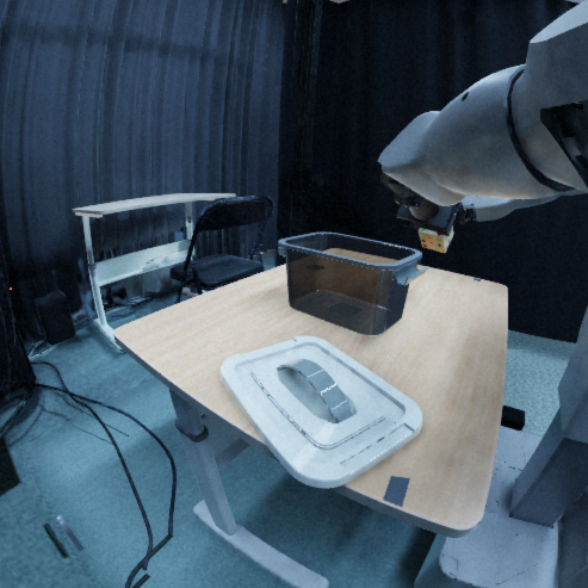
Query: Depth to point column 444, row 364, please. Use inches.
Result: 16.7 inches
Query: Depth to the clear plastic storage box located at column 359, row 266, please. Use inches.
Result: 18.2 inches
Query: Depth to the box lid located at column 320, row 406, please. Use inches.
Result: 13.4 inches
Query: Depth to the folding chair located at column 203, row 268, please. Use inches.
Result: 54.0 inches
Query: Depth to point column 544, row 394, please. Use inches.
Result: 44.0 inches
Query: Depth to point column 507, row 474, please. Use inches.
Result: 21.8 inches
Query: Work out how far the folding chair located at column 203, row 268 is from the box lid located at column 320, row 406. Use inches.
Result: 45.0 inches
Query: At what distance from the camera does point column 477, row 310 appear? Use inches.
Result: 23.8 inches
